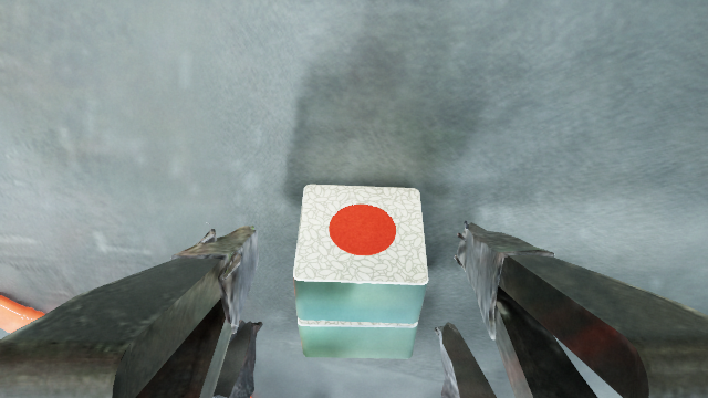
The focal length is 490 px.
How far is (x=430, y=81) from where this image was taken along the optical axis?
0.420 ft

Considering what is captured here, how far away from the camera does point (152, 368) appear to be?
82 mm

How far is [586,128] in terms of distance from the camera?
138 millimetres

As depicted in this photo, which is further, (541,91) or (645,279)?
(645,279)

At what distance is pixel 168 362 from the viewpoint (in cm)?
11.3

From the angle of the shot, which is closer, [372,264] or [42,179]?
[372,264]

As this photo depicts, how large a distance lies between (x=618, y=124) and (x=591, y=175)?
20 mm

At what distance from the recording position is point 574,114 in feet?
0.442

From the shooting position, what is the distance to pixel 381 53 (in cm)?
12.2

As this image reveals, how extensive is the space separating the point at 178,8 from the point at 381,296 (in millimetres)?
89

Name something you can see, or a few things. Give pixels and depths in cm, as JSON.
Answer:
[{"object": "teal block", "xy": [374, 239], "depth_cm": 14.0}]

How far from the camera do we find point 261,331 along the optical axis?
8.90 inches

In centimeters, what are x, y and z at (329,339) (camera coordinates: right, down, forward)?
(-0.8, 4.4, 15.3)

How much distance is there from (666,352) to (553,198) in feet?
0.302

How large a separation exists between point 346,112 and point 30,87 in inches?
3.36

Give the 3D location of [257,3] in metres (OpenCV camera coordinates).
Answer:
(-0.022, -0.045, 0.114)

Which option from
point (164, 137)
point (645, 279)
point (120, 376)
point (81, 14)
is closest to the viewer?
point (120, 376)

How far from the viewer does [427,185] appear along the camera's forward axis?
0.156 meters
